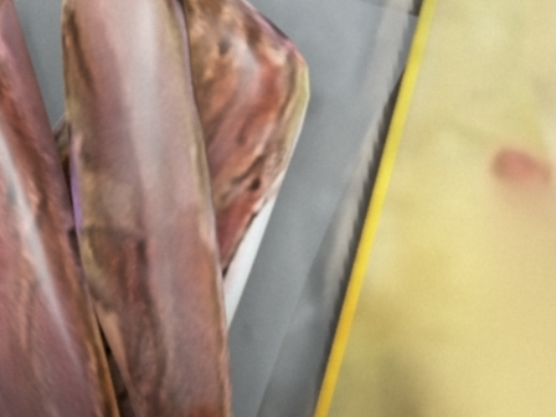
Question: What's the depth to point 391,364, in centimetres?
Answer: around 24.5 centimetres

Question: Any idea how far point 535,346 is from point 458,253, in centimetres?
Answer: around 3.0 centimetres

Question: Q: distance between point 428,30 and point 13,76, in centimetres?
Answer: around 10.3 centimetres

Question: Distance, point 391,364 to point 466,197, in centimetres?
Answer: around 4.7 centimetres

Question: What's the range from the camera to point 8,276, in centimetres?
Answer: around 23.2 centimetres

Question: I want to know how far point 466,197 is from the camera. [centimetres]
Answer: around 23.6 centimetres

